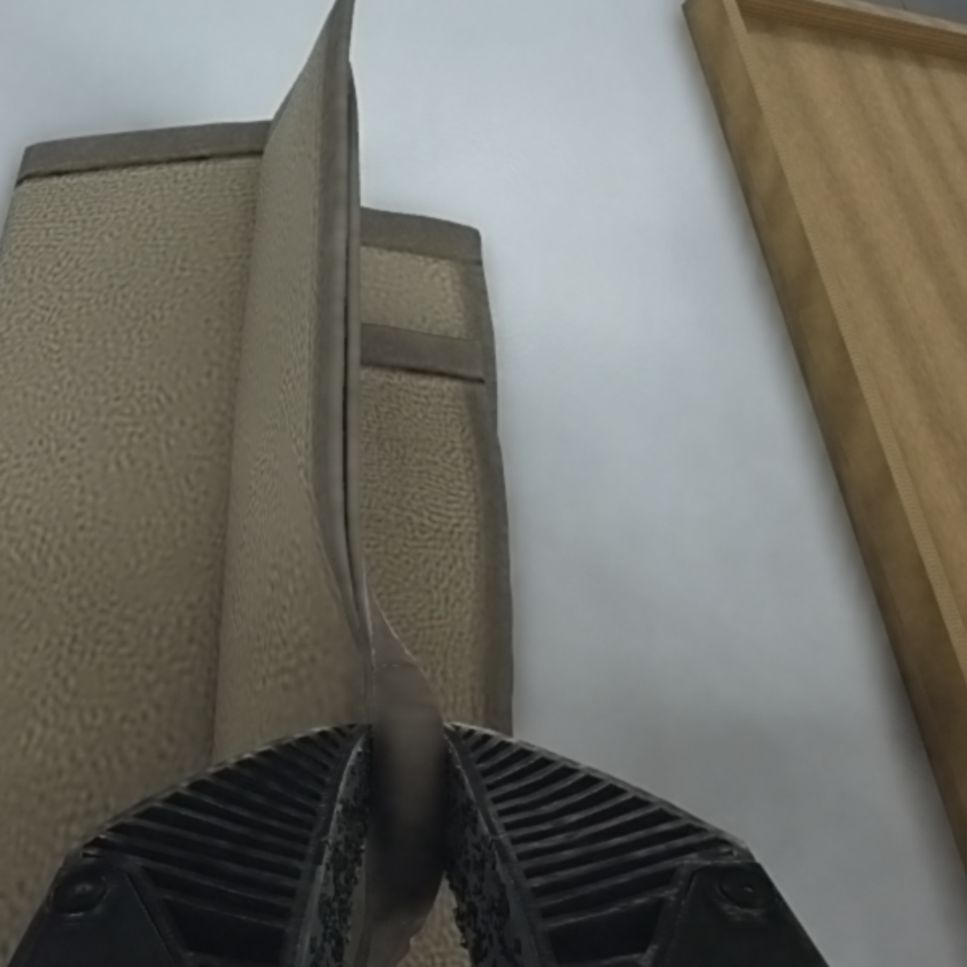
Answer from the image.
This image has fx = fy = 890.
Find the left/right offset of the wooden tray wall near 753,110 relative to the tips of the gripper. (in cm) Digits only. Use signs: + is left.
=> -17.1
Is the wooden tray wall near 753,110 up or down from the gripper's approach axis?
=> up
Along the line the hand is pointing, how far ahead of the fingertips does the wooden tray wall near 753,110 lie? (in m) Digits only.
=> 0.284
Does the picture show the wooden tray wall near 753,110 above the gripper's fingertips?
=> yes
